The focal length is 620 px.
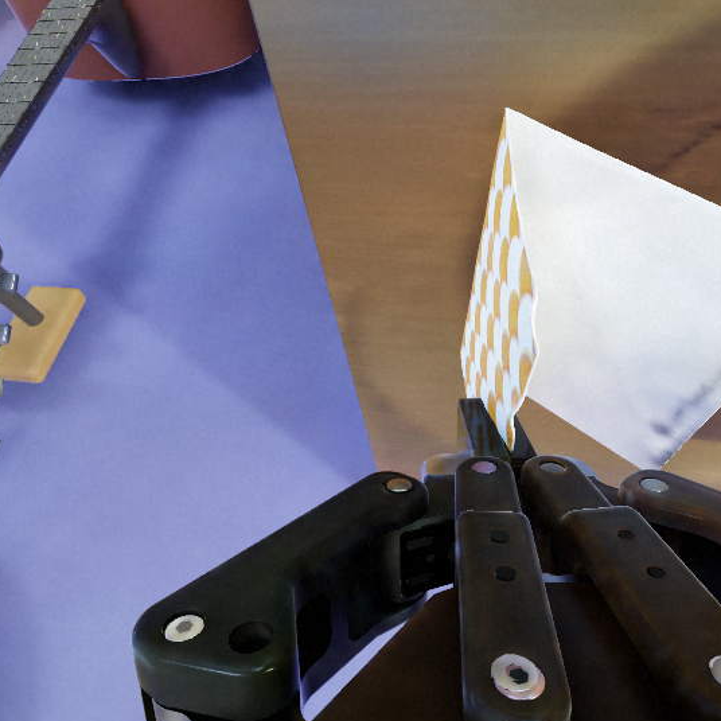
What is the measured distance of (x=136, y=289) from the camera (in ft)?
2.10

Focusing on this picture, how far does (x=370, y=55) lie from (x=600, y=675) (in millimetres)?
151

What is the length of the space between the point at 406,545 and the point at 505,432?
38mm

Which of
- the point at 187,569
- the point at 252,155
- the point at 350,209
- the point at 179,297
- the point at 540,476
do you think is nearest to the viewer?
the point at 540,476

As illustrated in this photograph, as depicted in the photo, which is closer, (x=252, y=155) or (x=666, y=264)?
(x=666, y=264)

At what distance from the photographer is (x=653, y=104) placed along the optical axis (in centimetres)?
16.1

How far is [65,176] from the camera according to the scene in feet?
2.48

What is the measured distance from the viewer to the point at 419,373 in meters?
0.29

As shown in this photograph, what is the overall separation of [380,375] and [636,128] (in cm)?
16.6

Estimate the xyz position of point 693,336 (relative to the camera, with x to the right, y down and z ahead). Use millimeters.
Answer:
(72, -5, 132)

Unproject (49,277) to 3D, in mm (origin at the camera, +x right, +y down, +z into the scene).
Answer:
(-325, -86, 665)

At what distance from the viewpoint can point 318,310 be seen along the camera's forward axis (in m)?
0.59

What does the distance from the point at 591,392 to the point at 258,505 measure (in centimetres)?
36.9

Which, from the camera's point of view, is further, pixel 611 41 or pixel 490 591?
pixel 611 41

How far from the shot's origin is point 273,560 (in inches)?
3.90

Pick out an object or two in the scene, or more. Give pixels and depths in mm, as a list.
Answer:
- folded card (632, 265): 130 mm

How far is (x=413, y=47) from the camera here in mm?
161

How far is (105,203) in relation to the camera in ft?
2.36
